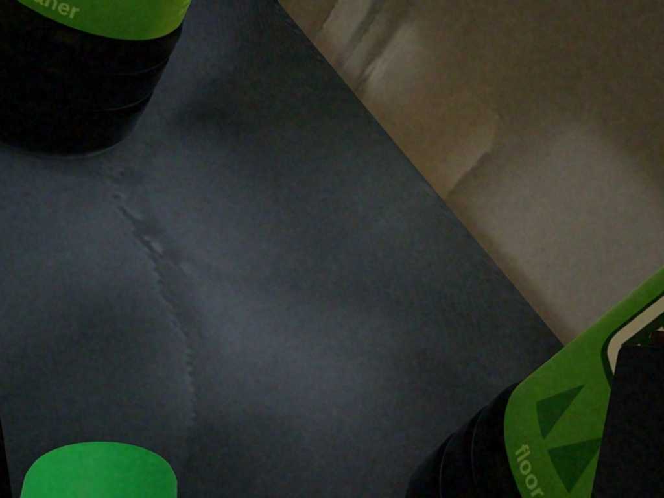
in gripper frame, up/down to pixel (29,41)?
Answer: Up by 30 mm.
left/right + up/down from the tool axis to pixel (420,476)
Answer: Right by 29 mm, then down by 85 mm.
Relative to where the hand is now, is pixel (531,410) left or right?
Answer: Right.
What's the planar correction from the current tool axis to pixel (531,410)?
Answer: Right by 51 mm, then down by 53 mm.
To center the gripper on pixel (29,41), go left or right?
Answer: Left.
